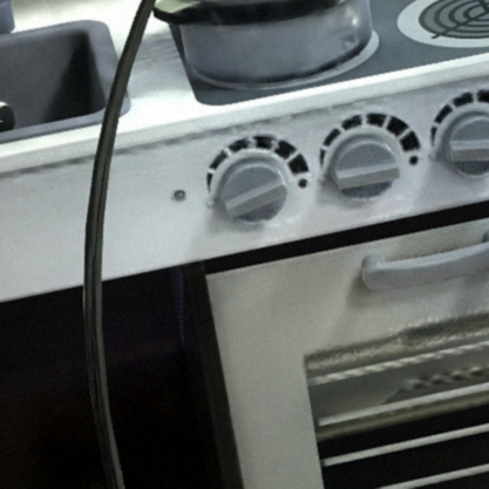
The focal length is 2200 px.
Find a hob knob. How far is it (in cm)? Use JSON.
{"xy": [263, 190], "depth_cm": 132.2}
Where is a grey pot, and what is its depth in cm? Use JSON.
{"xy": [325, 38], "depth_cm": 132.8}
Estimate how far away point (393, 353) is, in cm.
141.3
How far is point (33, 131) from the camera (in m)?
1.304
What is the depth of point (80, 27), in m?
1.459
